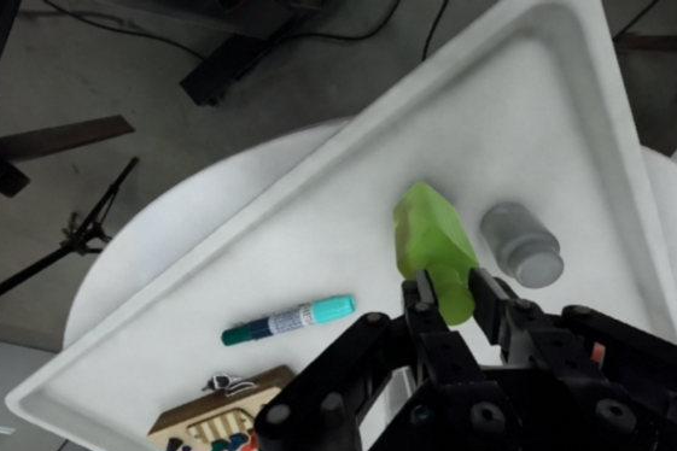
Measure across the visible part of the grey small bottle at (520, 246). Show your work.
Physical span ~ 4.2 cm
Opposite edges: (498, 267), (544, 225)
Apparent span = sqrt((544 - 498)**2 + (267 - 225)**2) = 62 px
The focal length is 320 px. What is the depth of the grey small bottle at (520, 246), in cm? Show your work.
Distance from the camera = focal length * physical span / apparent span = 320 * 4.2 / 62 = 21.7 cm
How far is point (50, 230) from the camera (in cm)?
108.6
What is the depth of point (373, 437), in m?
0.435
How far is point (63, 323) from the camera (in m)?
1.303
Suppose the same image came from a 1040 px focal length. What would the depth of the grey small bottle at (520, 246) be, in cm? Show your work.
Distance from the camera = focal length * physical span / apparent span = 1040 * 4.2 / 62 = 70.5 cm
